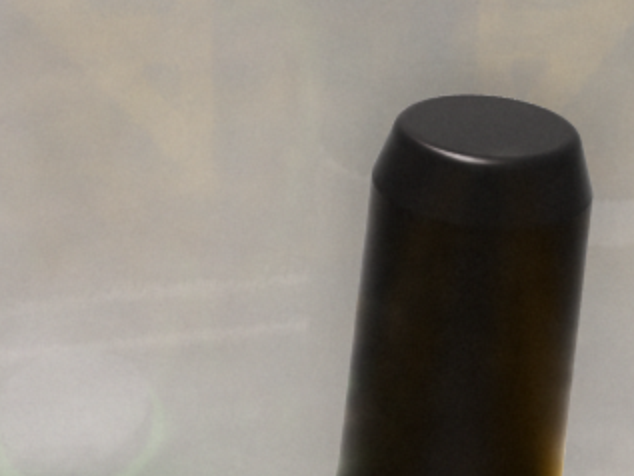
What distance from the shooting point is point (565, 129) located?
0.295 ft

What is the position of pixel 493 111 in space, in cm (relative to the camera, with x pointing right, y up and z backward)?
(1.2, 0.9, -9.2)

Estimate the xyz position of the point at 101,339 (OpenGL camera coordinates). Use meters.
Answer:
(-0.020, -0.010, -0.132)

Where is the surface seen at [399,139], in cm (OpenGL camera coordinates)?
(0.5, 0.6, -8.8)

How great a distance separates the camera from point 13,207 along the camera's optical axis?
0.125 meters

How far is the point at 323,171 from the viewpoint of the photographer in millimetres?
123

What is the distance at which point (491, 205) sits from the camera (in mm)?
85

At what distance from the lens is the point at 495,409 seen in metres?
0.091

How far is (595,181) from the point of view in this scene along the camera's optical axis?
0.408ft

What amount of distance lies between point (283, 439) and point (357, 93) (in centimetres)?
3.8

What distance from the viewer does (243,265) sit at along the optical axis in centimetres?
12.8

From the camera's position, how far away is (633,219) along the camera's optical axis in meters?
0.126

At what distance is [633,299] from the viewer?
0.131 m

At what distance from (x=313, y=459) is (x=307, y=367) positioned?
1.1 centimetres
